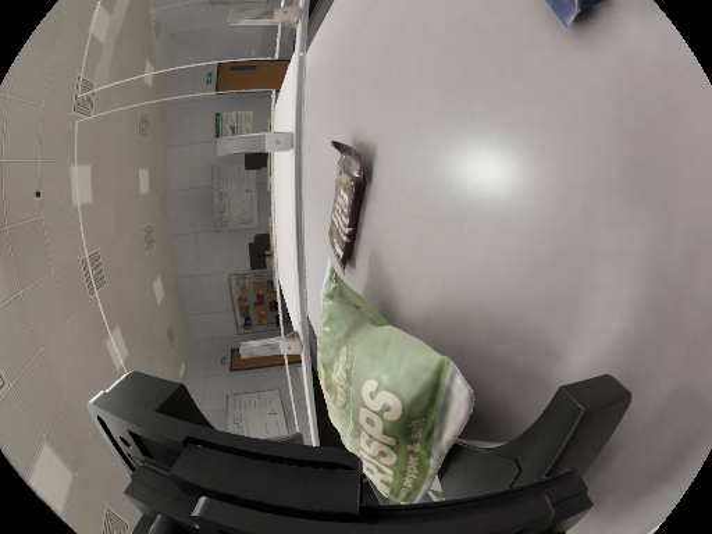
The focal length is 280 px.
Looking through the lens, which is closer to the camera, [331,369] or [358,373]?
[358,373]

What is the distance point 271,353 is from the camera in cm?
67.7

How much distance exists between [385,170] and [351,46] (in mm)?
175

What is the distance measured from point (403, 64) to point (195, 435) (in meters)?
0.217

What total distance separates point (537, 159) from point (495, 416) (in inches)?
4.73

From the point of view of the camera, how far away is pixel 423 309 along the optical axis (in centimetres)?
17.4

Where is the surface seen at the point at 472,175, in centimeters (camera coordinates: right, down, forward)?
(5.6, -4.4, 12.0)

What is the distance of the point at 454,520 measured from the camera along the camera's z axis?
0.022 metres

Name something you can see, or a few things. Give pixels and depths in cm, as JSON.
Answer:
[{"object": "green chip bag", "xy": [371, 405], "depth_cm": 11.3}, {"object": "dark brown snack bar", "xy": [349, 206], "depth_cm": 24.9}]

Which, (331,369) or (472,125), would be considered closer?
(472,125)

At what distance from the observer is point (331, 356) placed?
0.180 m

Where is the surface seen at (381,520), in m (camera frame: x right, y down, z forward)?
(0.004, 0.037, 0.028)

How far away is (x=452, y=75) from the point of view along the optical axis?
0.381 ft

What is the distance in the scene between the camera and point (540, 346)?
0.296 feet

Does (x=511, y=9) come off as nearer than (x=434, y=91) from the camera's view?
Yes

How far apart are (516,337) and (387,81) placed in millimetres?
197

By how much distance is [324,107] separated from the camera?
354 mm

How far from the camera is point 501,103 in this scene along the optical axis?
9.3cm
